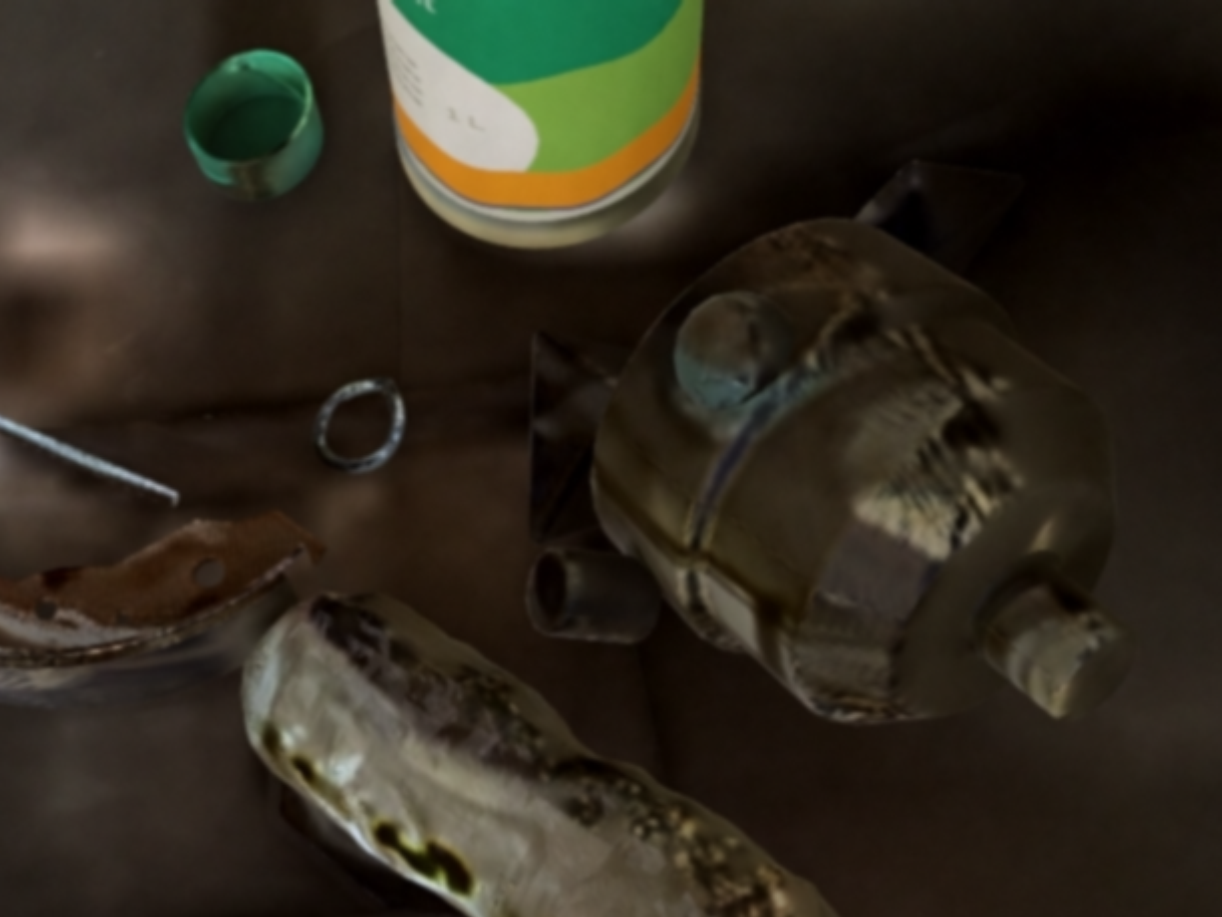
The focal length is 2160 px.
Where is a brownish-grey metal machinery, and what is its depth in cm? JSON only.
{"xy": [803, 368], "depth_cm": 53.5}
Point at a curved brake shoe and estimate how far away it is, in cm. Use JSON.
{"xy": [67, 667], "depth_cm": 61.9}
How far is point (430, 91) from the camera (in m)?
0.622
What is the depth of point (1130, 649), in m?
0.518
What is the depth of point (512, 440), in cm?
66.5
